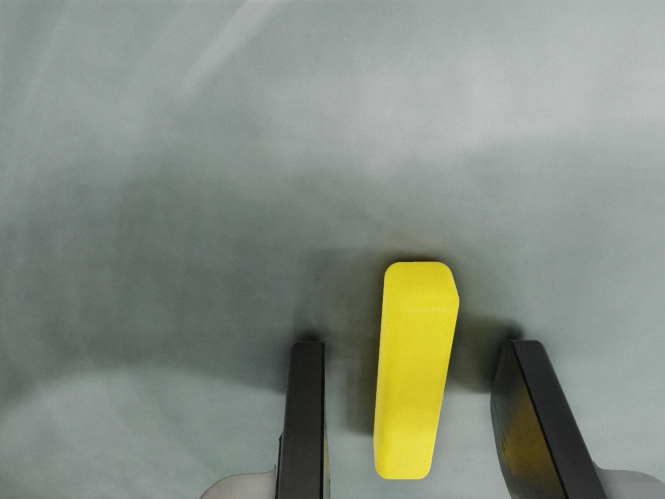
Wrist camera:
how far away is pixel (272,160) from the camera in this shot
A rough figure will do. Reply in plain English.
It's about 9 centimeters away.
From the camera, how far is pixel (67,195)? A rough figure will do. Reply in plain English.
Pixel (67,195) sits about 9 centimeters away.
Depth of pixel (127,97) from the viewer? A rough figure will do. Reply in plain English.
Looks like 8 centimeters.
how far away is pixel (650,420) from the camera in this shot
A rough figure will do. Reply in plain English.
The depth is 13 centimeters.
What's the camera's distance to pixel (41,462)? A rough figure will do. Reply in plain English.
Depth: 12 centimeters.
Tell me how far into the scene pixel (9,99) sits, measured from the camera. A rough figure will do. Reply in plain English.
It's 8 centimeters away.
